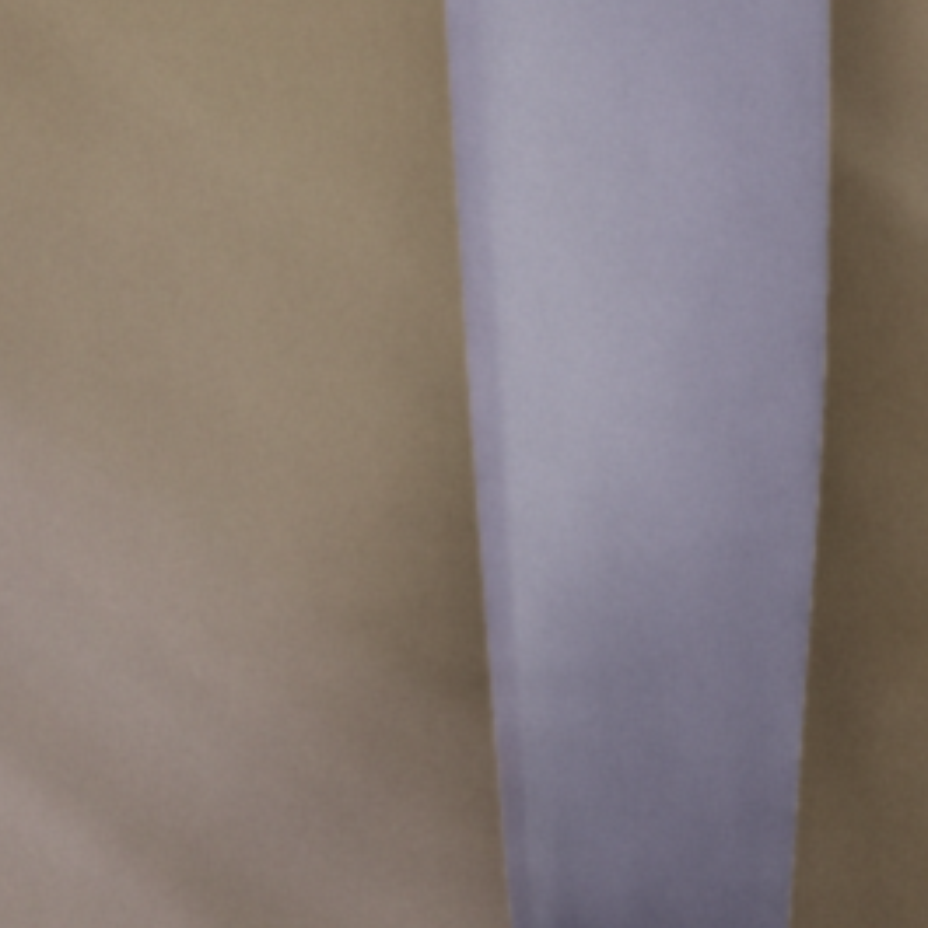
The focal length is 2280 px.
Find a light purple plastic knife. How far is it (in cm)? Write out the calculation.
Position in the image: (628, 789)
Endpoints: (470, 406), (822, 406)
Apparent size = 822 - 470 = 352 px
Real size: about 1.8 cm
Depth = focal length * real size / apparent size = 2280 * 1.8 / 352 = 11.7 cm
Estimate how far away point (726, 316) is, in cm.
11.4
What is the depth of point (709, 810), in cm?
11.5
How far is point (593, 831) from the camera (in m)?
0.114
